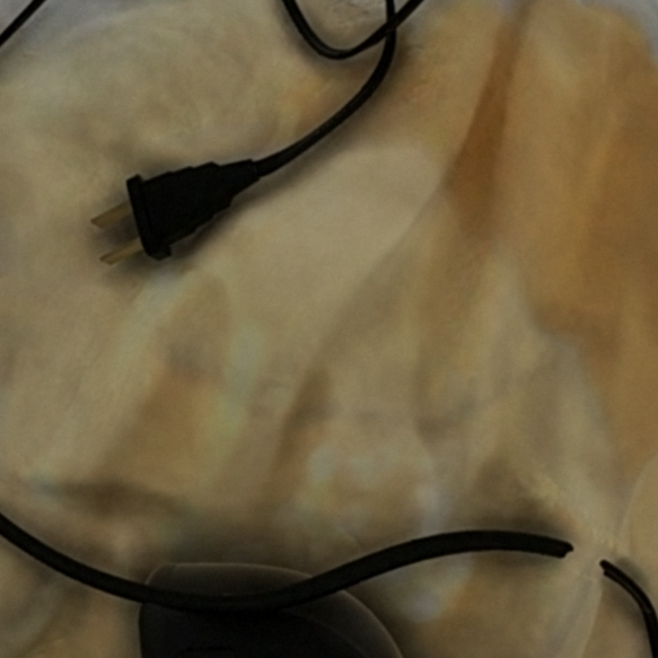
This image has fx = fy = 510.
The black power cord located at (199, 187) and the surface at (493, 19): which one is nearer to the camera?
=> The black power cord located at (199, 187).
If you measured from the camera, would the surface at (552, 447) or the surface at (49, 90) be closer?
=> The surface at (552, 447).
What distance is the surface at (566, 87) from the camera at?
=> 0.165 m.
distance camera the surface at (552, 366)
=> 0.144 m.
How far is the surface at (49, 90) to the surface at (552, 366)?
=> 0.192 m.
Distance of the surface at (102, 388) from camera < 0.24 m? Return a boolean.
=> True
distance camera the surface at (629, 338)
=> 0.139 m.
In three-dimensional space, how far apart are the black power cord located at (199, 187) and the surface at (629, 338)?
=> 0.135 m.
